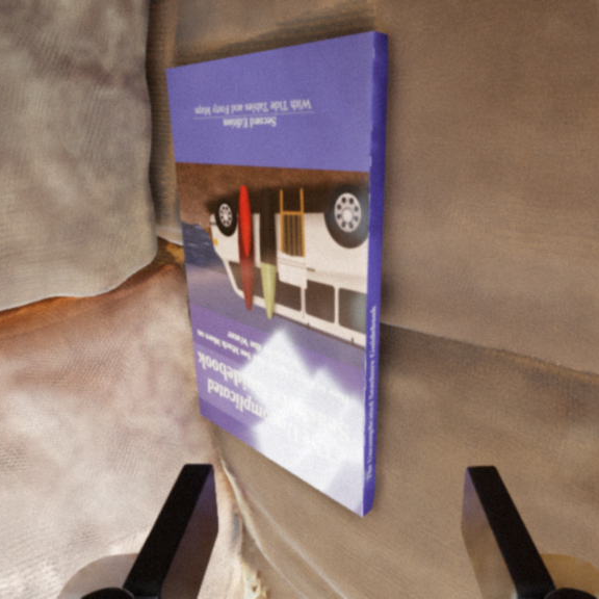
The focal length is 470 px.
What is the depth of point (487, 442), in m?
0.210
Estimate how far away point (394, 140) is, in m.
0.197
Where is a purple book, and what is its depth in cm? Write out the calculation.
Pixel: (284, 220)
Endpoints: (276, 49), (276, 462)
Apparent span = 462 − 49 = 413 px
Actual span ≈ 22.8 cm
Depth = focal length × actual span ÷ apparent span = 470 × 22.8 ÷ 413 = 25.9 cm
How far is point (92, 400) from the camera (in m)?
0.289
